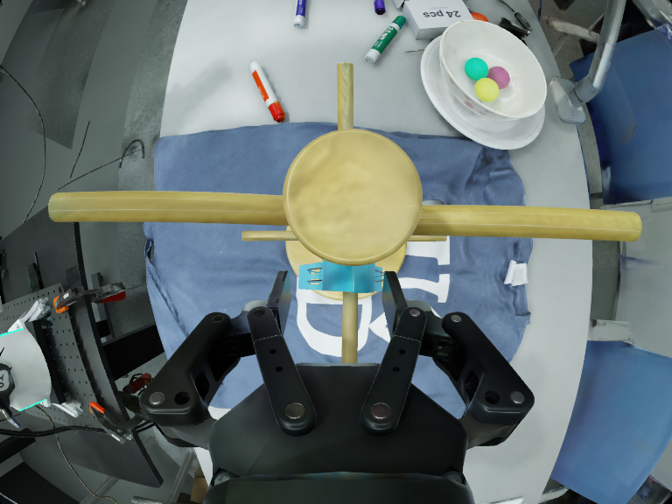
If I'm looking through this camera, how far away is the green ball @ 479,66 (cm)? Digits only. 33.0
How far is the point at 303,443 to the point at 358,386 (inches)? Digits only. 1.1
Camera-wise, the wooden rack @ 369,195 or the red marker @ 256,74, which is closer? wooden rack
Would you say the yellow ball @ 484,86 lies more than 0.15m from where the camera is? yep
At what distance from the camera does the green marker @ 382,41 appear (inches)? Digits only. 14.4
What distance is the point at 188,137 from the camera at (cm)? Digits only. 39.3
